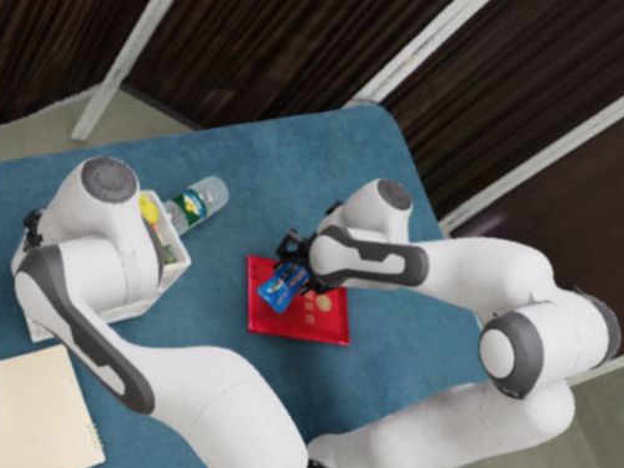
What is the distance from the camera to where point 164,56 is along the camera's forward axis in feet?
8.443

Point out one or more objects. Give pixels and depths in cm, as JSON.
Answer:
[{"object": "clear plastic bottle", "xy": [207, 202], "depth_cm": 207.4}]

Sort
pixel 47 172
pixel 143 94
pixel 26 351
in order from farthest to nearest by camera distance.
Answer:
pixel 143 94 → pixel 47 172 → pixel 26 351

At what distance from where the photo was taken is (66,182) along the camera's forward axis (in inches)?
52.91

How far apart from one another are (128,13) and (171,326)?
77.0 centimetres

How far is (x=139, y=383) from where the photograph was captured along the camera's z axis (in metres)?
1.208

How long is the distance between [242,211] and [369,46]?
47.2 cm

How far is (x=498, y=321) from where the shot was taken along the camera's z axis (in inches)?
58.55

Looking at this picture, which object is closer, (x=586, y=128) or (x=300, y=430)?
(x=300, y=430)

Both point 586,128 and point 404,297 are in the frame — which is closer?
point 404,297

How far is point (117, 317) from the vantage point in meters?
1.955

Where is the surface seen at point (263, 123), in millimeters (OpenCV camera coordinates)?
(-101, -228, 2285)

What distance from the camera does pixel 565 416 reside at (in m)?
1.539

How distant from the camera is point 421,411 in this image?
1.705m

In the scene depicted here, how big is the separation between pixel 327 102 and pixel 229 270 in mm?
600

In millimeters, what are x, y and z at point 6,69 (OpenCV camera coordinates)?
(-624, -335, 2262)

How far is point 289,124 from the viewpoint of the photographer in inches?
91.19

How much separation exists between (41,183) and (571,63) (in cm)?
112.2
